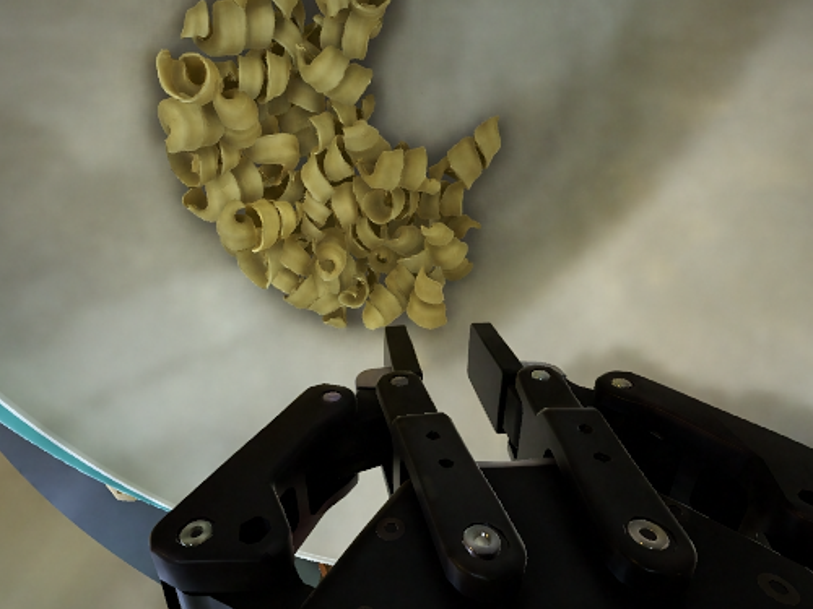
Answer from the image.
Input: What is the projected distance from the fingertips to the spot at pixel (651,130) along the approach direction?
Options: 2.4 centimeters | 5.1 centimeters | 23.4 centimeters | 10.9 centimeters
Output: 5.1 centimeters
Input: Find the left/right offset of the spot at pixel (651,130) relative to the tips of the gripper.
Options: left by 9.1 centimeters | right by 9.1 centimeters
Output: right by 9.1 centimeters
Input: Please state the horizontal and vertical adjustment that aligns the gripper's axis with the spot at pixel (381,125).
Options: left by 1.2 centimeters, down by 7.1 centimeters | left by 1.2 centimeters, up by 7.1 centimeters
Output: left by 1.2 centimeters, up by 7.1 centimeters
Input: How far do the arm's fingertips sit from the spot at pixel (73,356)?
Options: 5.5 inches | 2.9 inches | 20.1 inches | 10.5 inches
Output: 5.5 inches
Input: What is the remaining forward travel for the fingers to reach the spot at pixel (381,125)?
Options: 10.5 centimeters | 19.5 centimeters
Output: 10.5 centimeters
